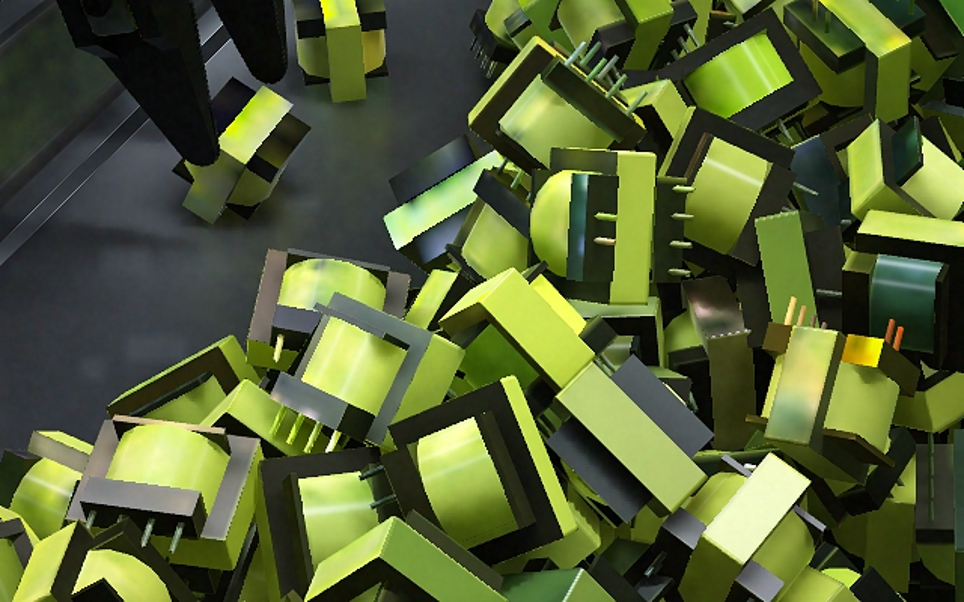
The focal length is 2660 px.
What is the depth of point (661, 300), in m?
0.46
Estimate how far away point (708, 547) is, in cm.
38.8
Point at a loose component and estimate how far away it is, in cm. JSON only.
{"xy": [399, 358], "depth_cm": 39.4}
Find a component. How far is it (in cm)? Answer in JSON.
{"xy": [259, 158], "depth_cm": 53.6}
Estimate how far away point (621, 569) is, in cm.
39.7
